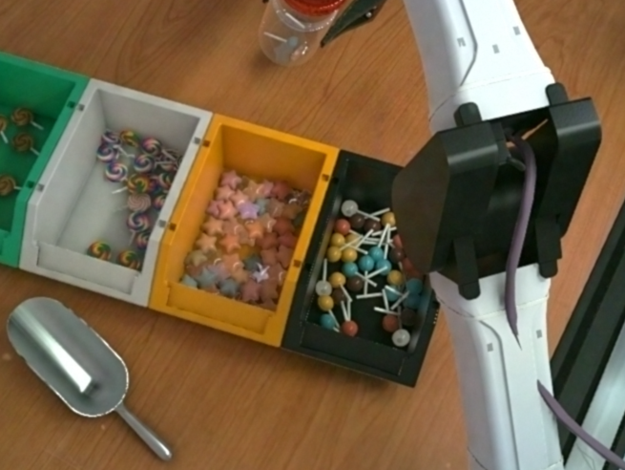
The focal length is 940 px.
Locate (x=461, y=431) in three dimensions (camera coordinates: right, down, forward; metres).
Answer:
(0.129, 0.170, 0.829)

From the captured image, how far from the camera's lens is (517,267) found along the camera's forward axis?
0.57 meters

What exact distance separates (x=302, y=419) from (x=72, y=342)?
0.21 meters

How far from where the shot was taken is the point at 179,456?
0.80 m

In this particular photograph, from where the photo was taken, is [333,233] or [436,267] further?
[333,233]

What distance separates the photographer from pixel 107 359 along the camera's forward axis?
814 mm

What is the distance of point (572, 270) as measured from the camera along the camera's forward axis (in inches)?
35.75

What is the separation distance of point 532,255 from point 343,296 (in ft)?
1.00

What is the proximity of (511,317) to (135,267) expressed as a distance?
1.332ft

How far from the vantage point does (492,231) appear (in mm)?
554

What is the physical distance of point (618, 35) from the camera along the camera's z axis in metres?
1.04

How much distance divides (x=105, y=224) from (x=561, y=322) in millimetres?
436

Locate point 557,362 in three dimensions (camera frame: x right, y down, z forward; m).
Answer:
(0.222, 0.115, 0.863)

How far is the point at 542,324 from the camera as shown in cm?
58.5

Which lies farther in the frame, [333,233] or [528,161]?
[333,233]

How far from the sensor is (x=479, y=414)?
23.84 inches

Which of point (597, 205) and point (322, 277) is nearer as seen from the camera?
point (322, 277)
